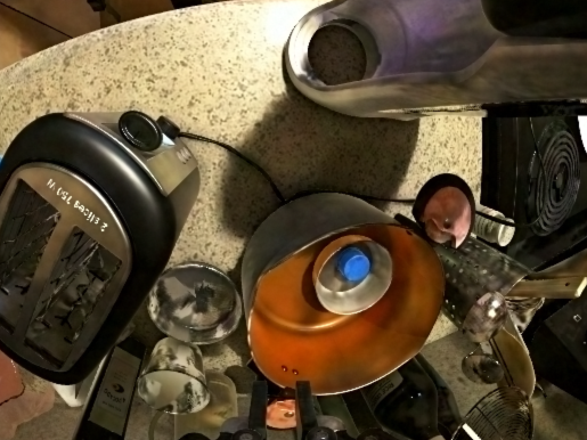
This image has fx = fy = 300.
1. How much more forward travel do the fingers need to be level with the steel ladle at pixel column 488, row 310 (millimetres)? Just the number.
85
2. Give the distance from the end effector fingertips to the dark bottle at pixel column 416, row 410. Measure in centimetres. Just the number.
26.0
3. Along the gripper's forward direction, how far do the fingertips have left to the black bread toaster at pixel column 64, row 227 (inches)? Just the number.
1.2
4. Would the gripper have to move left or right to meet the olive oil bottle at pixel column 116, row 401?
left
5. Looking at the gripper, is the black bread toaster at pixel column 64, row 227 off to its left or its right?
left
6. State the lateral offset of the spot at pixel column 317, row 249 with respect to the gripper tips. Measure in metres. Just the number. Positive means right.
0.057
